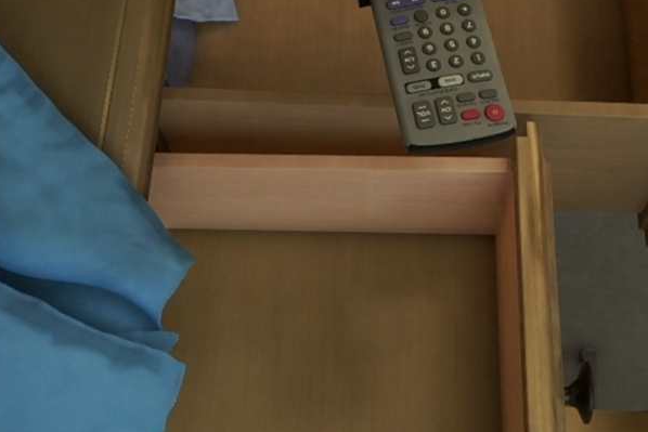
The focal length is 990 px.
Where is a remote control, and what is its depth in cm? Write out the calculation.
Pixel: (418, 55)
Edge pixels: (378, 34), (482, 4)
Size in the image = √((482 - 378)² + (34 - 4)²) = 108 px
True size ≈ 5.2 cm
Depth = focal length × true size / size in the image = 990 × 5.2 / 108 = 47.7 cm
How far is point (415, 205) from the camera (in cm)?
56.2
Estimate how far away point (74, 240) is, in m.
0.438
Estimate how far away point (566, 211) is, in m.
1.271
